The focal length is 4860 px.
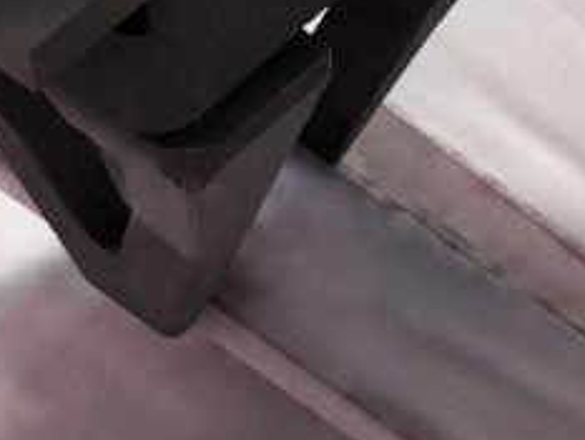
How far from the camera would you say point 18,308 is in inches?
22.59

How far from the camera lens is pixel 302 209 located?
21.33 inches

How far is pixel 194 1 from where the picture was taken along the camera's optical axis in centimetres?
45.2

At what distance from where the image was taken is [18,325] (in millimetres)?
572

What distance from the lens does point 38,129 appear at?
0.523 meters

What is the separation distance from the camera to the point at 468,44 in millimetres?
572

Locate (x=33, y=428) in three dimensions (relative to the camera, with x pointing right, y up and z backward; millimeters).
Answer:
(-30, -24, -562)

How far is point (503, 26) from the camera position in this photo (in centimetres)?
57.4

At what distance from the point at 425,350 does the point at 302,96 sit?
64mm

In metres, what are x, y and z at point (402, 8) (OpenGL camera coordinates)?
(0.012, 0.022, -0.517)

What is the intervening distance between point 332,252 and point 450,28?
47 mm

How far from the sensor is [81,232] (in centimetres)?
53.2

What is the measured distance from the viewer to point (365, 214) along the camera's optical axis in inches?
21.30

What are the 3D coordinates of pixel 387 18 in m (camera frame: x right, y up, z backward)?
(0.010, 0.021, -0.520)
